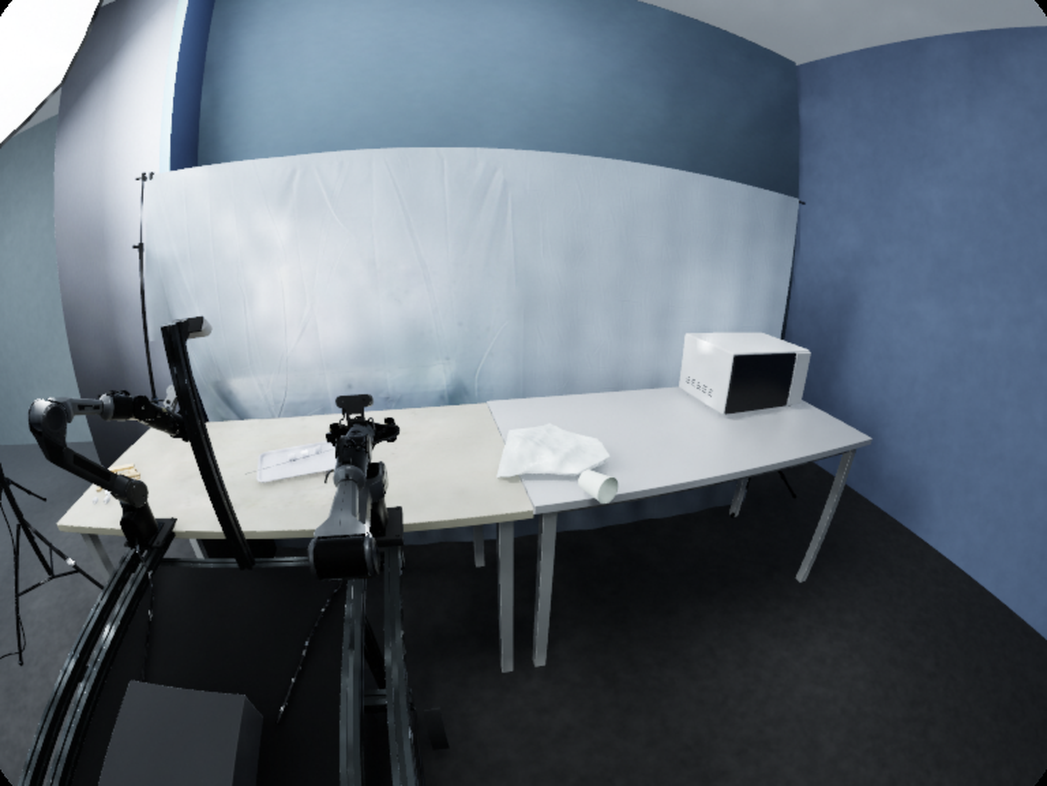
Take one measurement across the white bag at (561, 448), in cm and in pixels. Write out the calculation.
Actual size ≈ 29.0 cm
Edges: (503, 450), (605, 448)
Size in the image = √((605 − 503)² + (450 − 448)²) = 102 px
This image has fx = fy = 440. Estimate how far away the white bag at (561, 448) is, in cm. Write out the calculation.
Depth = focal length × actual size / size in the image = 440 × 29.0 / 102 = 125.1 cm
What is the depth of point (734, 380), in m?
1.480
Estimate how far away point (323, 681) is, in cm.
55.8
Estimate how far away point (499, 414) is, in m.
1.562
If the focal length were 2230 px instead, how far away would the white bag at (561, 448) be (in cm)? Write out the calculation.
Depth = focal length × actual size / size in the image = 2230 × 29.0 / 102 = 634.0 cm
